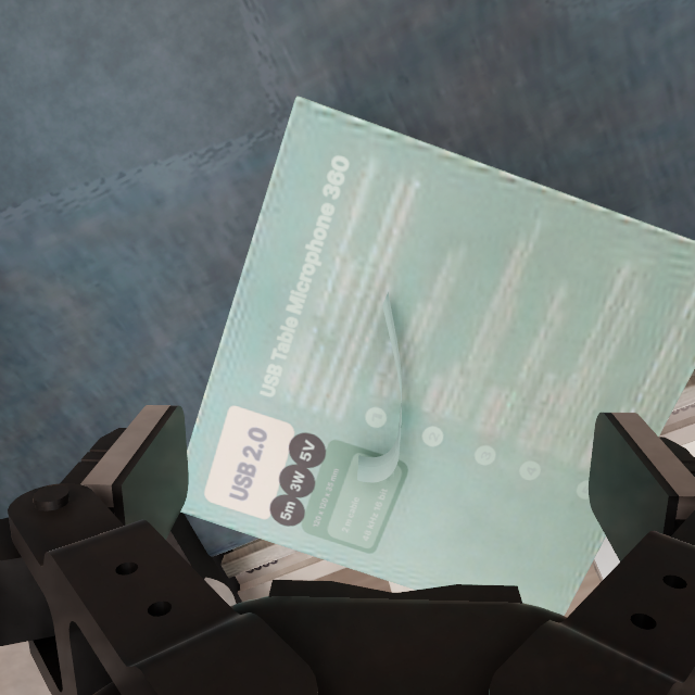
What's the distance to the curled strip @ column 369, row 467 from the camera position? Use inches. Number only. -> 10.2
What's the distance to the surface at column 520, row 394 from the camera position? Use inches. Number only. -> 10.1
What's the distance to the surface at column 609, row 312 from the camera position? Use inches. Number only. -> 9.7
